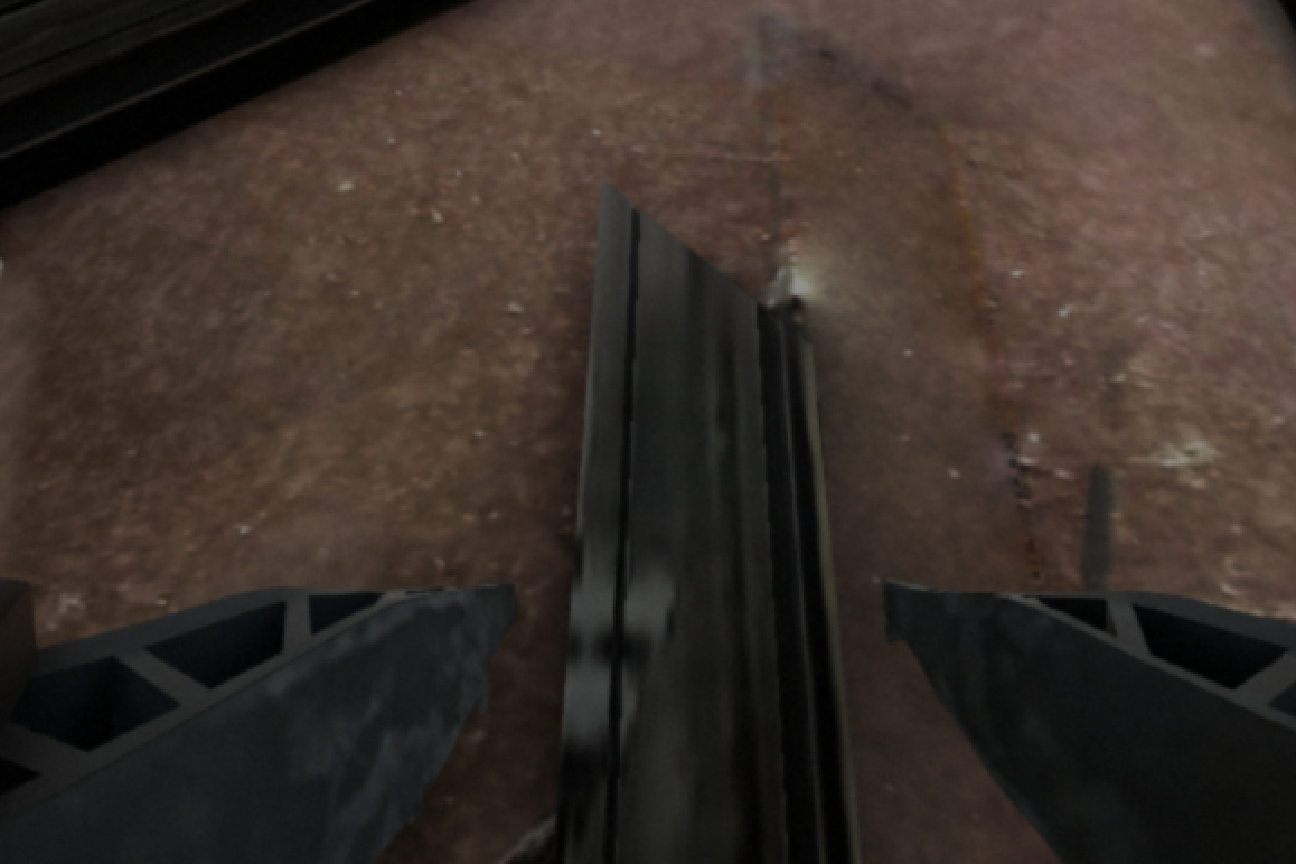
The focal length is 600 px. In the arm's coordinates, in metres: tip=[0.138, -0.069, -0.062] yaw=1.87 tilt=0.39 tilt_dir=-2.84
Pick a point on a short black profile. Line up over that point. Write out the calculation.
Short black profile: at (115, 144)
Going straight down, the gripper lands at: (699, 636)
Gap right in the picture ≈ -0.166 m
Gap up in the picture ≈ 0.135 m
Picture right, in the arm's axes = (cos(yaw), sin(yaw)) = (cos(1.87), sin(1.87)) = (-0.295, 0.956)
Picture up, in the arm's axes = (-sin(yaw), cos(yaw)) = (-0.956, -0.295)
Move = gap right · picture right + gap up · picture up = -0.166 · (-0.295, 0.956) + 0.135 · (-0.956, -0.295) = (-0.080, -0.199) m
Goal = tip + move = (0.138, -0.069) + (-0.080, -0.199) = (0.058, -0.268) m
Length of the move = √((-0.080)² + (-0.199)²) = 0.214 m
Lined up before moving (within 0.02 m)? 0.214 ≥ 0.02, so no
